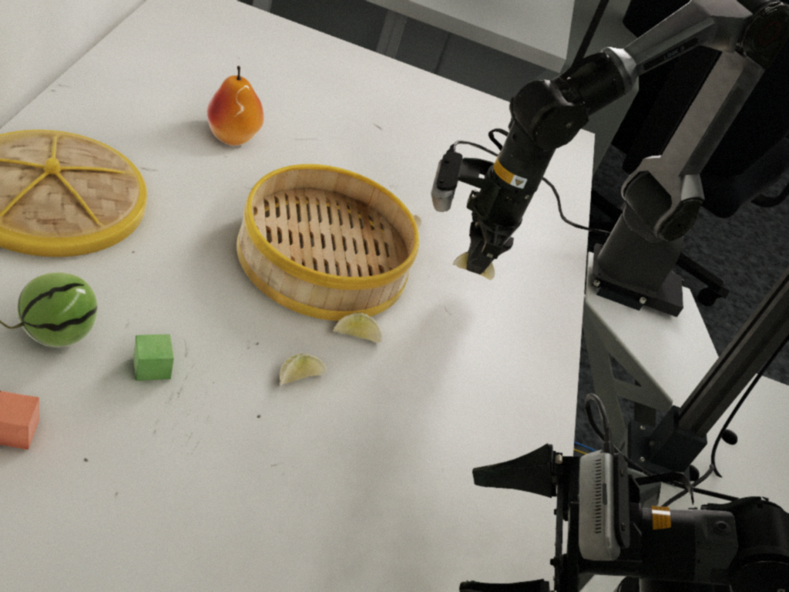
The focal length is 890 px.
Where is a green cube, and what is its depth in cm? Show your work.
Location: (151, 361)
Edges: (153, 334), (154, 379)
Size in the image = √((154 - 153)² + (379 - 334)²) = 45 px
Real size ≈ 4.7 cm
Distance from the camera = focal length × real size / size in the image = 890 × 4.7 / 45 = 93.0 cm
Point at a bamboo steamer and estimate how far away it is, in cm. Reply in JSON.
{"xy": [347, 190], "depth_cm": 118.5}
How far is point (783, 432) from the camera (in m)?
1.169
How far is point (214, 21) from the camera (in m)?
1.485
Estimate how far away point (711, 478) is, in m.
1.072
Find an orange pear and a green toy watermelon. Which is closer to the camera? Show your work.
Orange pear: pixel (229, 113), depth ≈ 120.3 cm
Green toy watermelon: pixel (49, 307), depth ≈ 86.0 cm
Comparison: 86.0 < 120.3
Closer to the camera: green toy watermelon
